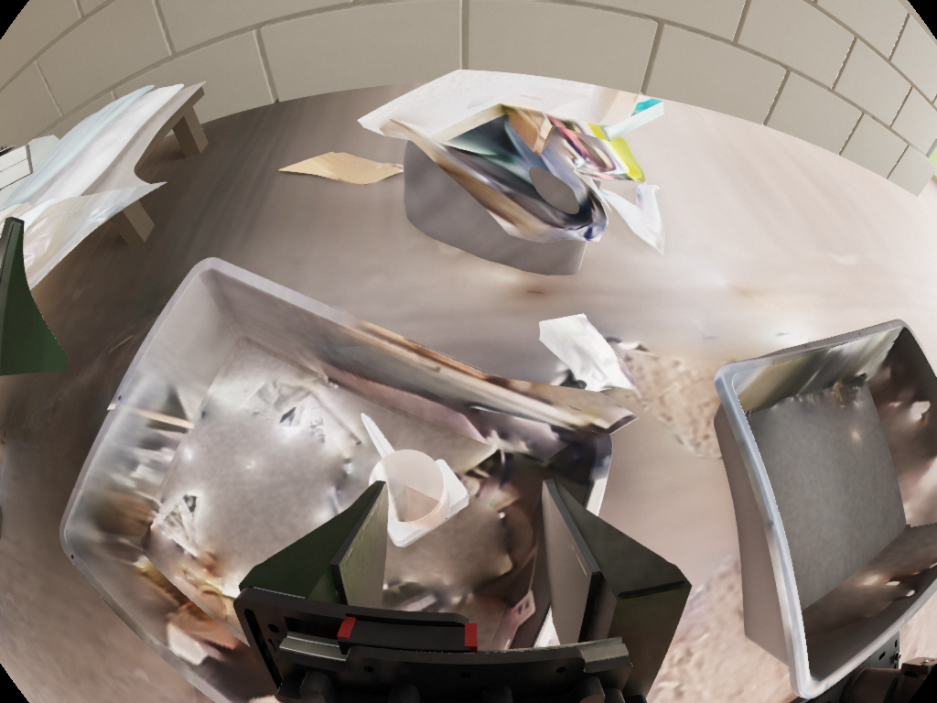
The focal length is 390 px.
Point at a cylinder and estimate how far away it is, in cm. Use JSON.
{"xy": [430, 506], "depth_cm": 18.3}
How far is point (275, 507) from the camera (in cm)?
26.5
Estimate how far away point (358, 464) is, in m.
0.29
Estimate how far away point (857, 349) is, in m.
0.28
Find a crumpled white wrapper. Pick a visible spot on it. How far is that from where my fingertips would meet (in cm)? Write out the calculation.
Where the fingertips would meet: at (467, 508), depth: about 15.6 cm
Crumpled white wrapper: at (592, 348), depth: about 33.0 cm
Forward = object depth - fingertip depth = 33.0 - 15.6 = 17.4 cm
Right of the fingertips: about 11.0 cm
Down from the fingertips: about -7.0 cm
Straight-line distance = sqrt(forward^2 + right^2 + down^2) = sqrt(17.4^2 + 11.0^2 + (-7.0)^2) = 21.7 cm
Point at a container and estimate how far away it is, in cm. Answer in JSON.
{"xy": [536, 186], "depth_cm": 32.6}
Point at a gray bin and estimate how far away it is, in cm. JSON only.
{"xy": [854, 417], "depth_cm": 30.3}
